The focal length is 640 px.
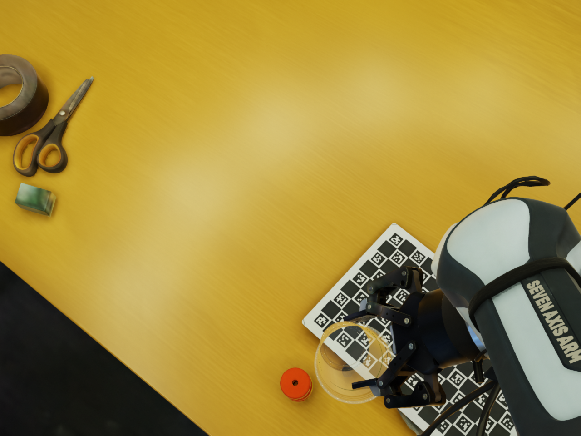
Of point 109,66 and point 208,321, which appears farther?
point 109,66

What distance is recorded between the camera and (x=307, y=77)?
3.405ft

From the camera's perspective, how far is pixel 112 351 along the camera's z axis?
891mm

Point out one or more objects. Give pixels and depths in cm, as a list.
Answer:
- orange disc (287, 382): 80.4 cm
- small green box (30, 195): 96.2 cm
- scissors (55, 131): 101.8 cm

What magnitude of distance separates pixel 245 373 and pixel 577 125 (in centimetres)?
61.5

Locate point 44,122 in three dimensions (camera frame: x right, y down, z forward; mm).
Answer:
(-396, -153, 1038)

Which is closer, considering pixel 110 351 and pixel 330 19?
pixel 110 351

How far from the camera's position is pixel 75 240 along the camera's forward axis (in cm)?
95.7

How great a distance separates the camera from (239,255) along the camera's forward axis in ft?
3.056

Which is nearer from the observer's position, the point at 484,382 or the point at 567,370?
the point at 567,370

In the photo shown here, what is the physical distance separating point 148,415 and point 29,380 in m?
0.375

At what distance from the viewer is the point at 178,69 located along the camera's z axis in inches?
41.72

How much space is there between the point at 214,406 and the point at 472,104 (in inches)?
23.23

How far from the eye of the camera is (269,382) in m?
0.862

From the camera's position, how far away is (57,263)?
945 mm

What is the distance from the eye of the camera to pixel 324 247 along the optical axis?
92.8 centimetres

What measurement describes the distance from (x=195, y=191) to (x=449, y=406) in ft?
1.543

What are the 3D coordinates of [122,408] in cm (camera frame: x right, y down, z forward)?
(-48.0, 54.5, 184.2)
